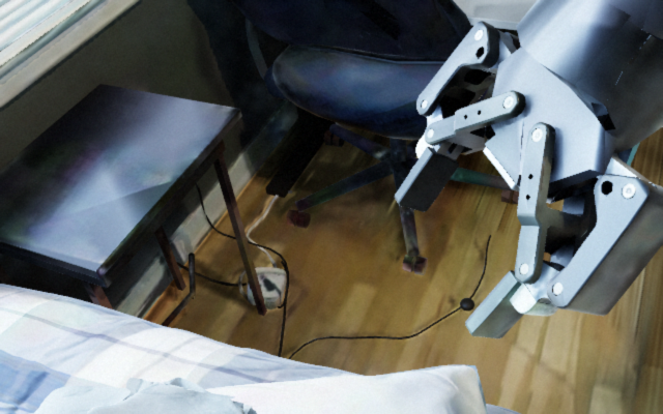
Q1. distance camera the point at (52, 173)
A. 1.29 m
B. 2.62 m
C. 1.84 m
D. 3.74 m
A1. A. 1.29 m

Q2. distance camera the point at (569, 345)
A. 1.67 m
B. 0.89 m
A2. A. 1.67 m

Q3. distance camera the point at (370, 296)
A. 1.85 m
B. 0.88 m
A3. A. 1.85 m

Q4. distance camera the point at (651, 312)
A. 0.40 m
B. 0.20 m
C. 1.71 m
D. 0.83 m
A4. C. 1.71 m

